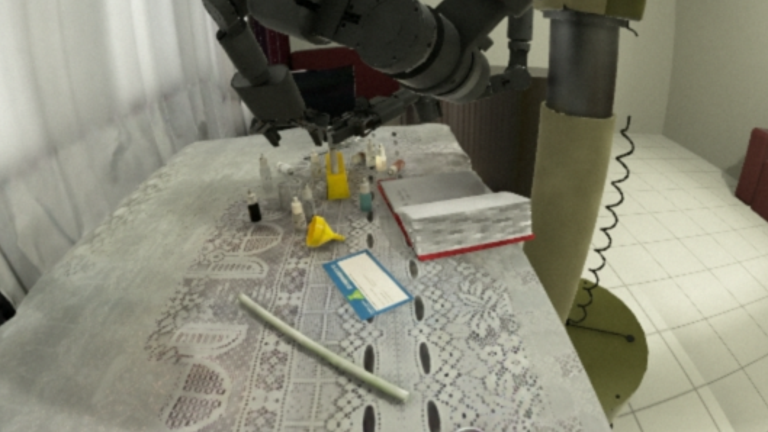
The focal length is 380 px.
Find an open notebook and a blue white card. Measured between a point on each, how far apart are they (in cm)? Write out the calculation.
Open notebook: at (460, 203), depth ≈ 62.8 cm
Blue white card: at (365, 284), depth ≈ 53.3 cm
Offset in the image plane ≈ 20.0 cm
Depth offset = 62.8 - 53.3 = 9.5 cm
Total distance = √(offset in the image plane² + depth offset²) = √(20.0² + 9.5²) = 22.1 cm
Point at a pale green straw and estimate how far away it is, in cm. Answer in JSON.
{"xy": [362, 373], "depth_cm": 38.2}
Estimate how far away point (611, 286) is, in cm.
150.0
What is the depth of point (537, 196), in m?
0.72
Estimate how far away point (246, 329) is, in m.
0.46
